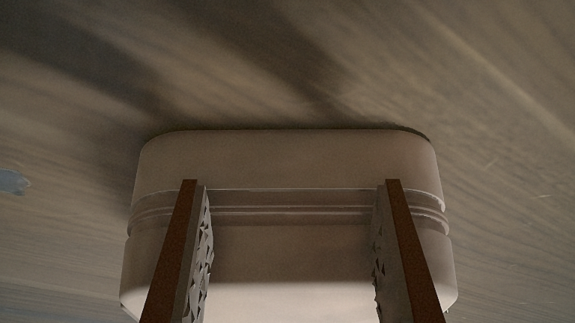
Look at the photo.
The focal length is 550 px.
What's the straight distance from the point at column 430, row 51 over to the point at column 537, row 306?
A) 34.3 inches
B) 12.1 inches
C) 20.4 inches
Answer:
B)
When you look at this picture and think about how far things are from the camera, which would you say is nearer, the point at column 184, row 233 or the point at column 476, row 112?
A) the point at column 476, row 112
B) the point at column 184, row 233
Answer:
B)
What's the camera depth reading for the point at column 464, row 296?
A) 13.9 inches
B) 22.5 inches
Answer:
A)
I'd like the distance from the camera to the point at column 132, row 48.
A) 2.4 inches
B) 5.3 inches
Answer:
B)
the depth at the point at column 25, row 140?
A) 22.7 inches
B) 6.8 inches
C) 12.4 inches
D) 3.7 inches
Answer:
B)
Need depth of the point at column 537, row 306 from the camera.
A) 14.9 inches
B) 8.2 inches
C) 49.6 inches
D) 27.2 inches
Answer:
A)
